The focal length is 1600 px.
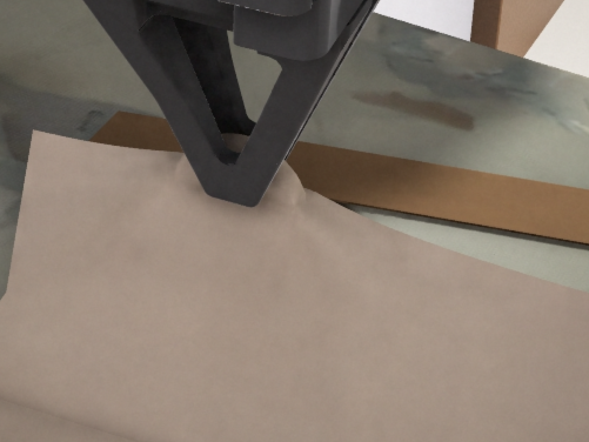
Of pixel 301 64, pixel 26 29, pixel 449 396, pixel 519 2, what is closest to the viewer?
pixel 301 64

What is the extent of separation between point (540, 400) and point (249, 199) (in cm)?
8.9

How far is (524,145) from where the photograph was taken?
0.511m

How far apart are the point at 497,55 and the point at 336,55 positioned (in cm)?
20.2

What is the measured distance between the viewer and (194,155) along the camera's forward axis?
0.408m

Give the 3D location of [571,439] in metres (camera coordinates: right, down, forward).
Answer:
(0.068, 0.054, 0.395)

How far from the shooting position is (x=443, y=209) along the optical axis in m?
0.484

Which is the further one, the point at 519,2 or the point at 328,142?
the point at 519,2

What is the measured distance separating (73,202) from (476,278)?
11.2cm

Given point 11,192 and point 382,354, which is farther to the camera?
point 11,192

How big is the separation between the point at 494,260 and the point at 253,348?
9.0 cm

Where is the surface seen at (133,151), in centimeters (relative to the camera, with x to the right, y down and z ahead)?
(-4.4, -1.9, 43.9)

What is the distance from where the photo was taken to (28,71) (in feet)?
1.764

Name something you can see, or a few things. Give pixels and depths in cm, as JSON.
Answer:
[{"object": "brown wooden ruler", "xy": [352, 186], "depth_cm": 49.2}]

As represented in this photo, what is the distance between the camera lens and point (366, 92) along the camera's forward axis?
0.531 metres

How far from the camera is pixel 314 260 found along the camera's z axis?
41.6 cm

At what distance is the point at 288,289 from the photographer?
0.417 metres

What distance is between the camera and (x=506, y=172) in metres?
0.501
